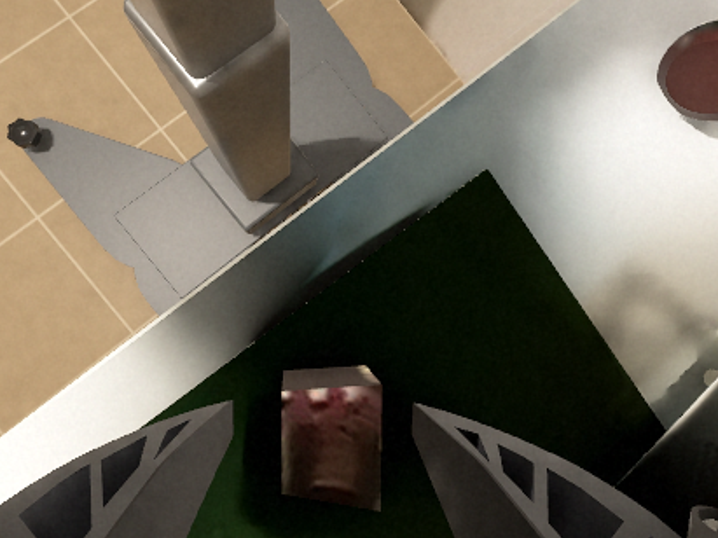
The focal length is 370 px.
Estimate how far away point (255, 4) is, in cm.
30.2
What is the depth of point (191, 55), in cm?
30.2
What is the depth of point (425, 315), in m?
0.138
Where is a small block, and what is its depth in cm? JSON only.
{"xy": [322, 444], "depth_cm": 10.7}
